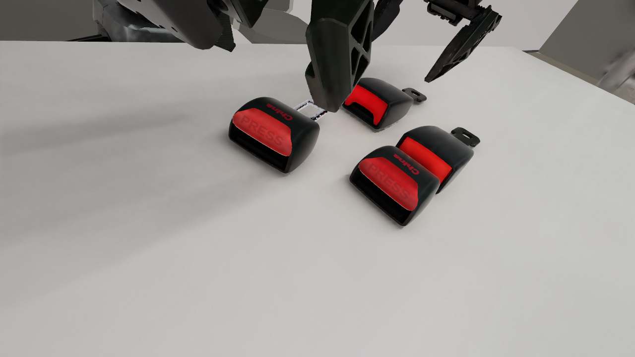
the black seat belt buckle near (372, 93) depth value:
26.7 cm
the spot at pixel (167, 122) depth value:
19.5 cm
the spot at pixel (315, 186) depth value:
19.4 cm
